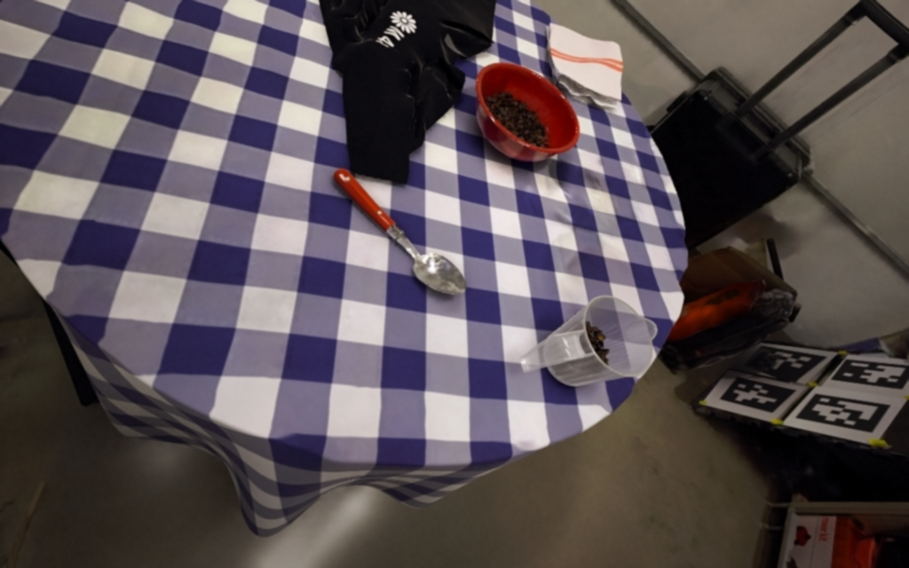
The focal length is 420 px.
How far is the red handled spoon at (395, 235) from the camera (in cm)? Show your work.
Actual size ≈ 17.6 cm
Edges: (340, 187), (461, 293)
Size in the image = √((461 − 340)² + (293 − 187)²) = 161 px
Distance from the camera = focal length × actual size ÷ size in the image = 420 × 17.6 ÷ 161 = 45.9 cm
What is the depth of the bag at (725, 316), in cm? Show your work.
Actual size ≈ 21.8 cm
Edges: (715, 293), (741, 352)
Size in the image = √((741 − 715)² + (352 − 293)²) = 64 px
Distance from the camera = focal length × actual size ÷ size in the image = 420 × 21.8 ÷ 64 = 143.1 cm
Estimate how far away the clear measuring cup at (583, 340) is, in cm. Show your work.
Actual size ≈ 7.3 cm
Edges: (567, 320), (614, 378)
Size in the image = √((614 − 567)² + (378 − 320)²) = 75 px
Distance from the camera = focal length × actual size ÷ size in the image = 420 × 7.3 ÷ 75 = 40.9 cm
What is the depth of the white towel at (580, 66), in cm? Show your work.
Actual size ≈ 13.9 cm
Edges: (547, 56), (620, 79)
Size in the image = √((620 − 547)² + (79 − 56)²) = 77 px
Distance from the camera = focal length × actual size ÷ size in the image = 420 × 13.9 ÷ 77 = 75.8 cm
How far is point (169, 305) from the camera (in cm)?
34.8
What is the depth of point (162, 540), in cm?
83.2
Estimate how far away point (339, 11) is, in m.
0.562
